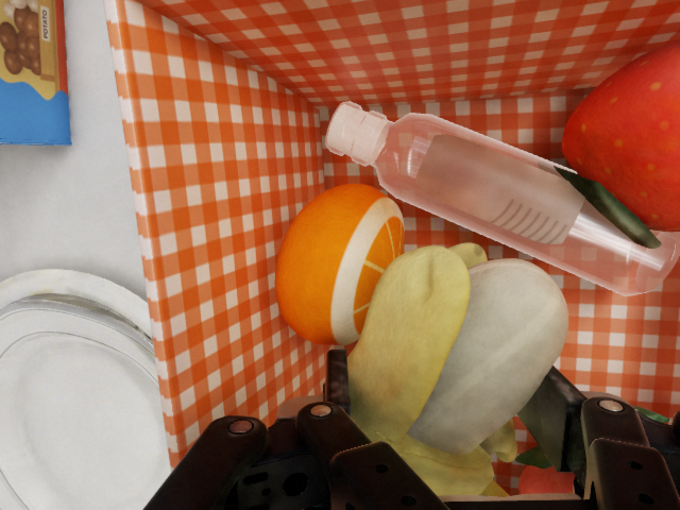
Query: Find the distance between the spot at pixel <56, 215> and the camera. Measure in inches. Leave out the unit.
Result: 9.7
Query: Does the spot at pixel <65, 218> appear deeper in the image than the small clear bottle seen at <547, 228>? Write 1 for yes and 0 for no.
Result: 1
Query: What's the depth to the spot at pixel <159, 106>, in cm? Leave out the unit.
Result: 11.7
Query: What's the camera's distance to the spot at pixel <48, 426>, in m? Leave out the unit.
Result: 0.271
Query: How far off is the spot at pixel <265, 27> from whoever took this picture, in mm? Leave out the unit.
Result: 124
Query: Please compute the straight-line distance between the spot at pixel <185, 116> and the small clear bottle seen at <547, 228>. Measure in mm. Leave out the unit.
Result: 111
